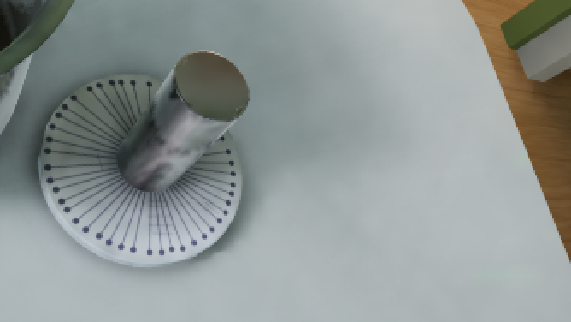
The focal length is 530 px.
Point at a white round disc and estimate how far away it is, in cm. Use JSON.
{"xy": [64, 155], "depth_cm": 24.9}
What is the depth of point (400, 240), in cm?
35.1
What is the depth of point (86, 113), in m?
0.26
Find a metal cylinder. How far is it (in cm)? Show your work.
Position in the image: (197, 115)
Opposite edges: (154, 96), (206, 149)
Size in the image = √((206 − 154)² + (149 − 96)²) = 74 px
True size ≈ 3.0 cm
Distance = focal length × true size ÷ size in the image = 530 × 3.0 ÷ 74 = 21.5 cm
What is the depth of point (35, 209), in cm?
24.1
